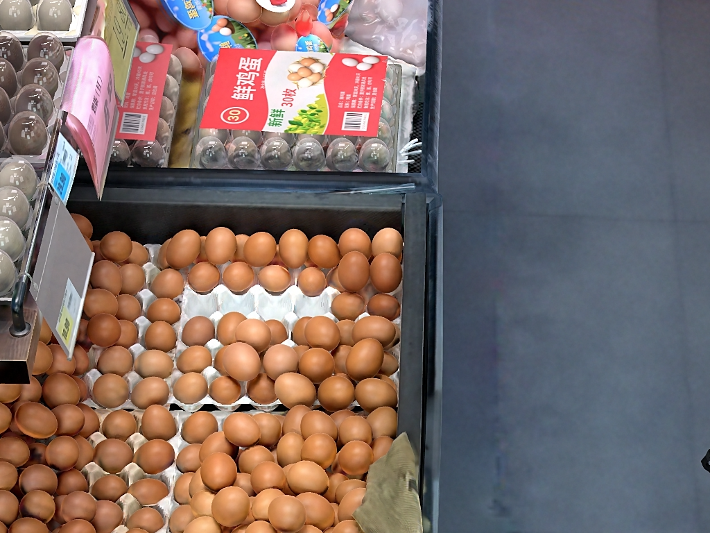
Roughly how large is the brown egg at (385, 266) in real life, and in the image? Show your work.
Physical span ≈ 5.1 cm
Opposite edges: (385, 253), (385, 292)
Apparent span = 292 - 253 = 39 px
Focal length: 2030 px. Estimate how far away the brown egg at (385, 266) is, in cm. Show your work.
Depth = focal length · physical span / apparent span = 2030 · 5.1 / 39 = 265.5 cm
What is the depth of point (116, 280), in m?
2.653
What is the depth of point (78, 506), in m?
2.357
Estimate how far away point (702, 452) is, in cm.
352.1
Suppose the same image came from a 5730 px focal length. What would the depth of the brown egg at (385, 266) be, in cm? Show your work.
Depth = focal length · physical span / apparent span = 5730 · 5.1 / 39 = 749.3 cm
